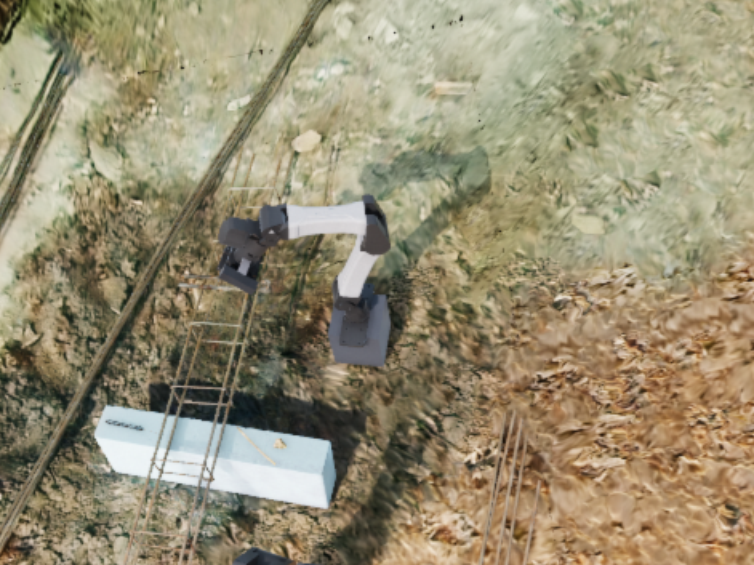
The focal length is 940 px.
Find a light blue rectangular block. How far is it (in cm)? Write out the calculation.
Location: (311, 471)
Endpoints: (217, 455), (335, 476)
Apparent span = sqrt((335 - 217)**2 + (476 - 455)**2) = 120 px
Actual span ~ 31.7 cm
Distance = focal length * actual span / apparent span = 940 * 31.7 / 120 = 248.3 cm
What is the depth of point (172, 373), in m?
2.653
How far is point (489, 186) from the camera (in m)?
2.932
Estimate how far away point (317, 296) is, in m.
2.744
